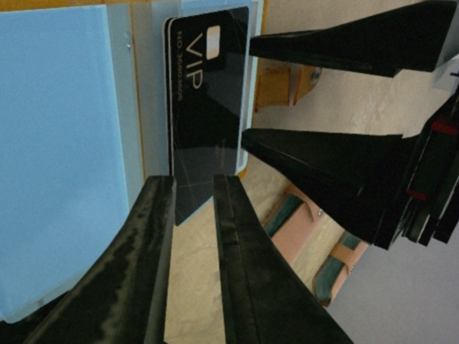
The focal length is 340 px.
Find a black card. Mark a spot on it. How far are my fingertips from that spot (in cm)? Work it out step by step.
Where the fingertips would meet: at (194, 210), depth ≈ 11.2 cm
Black card: at (194, 85), depth ≈ 12.8 cm
Forward = object depth - fingertip depth = 12.8 - 11.2 = 1.6 cm
Right of the fingertips ≈ 0.0 cm
Down from the fingertips ≈ -4.5 cm
Distance = √(forward² + right² + down²) = √(1.6² + 0.0² + (-4.5)²) = 4.8 cm
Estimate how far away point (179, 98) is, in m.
0.123
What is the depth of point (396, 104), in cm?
42.3
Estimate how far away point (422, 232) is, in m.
0.140
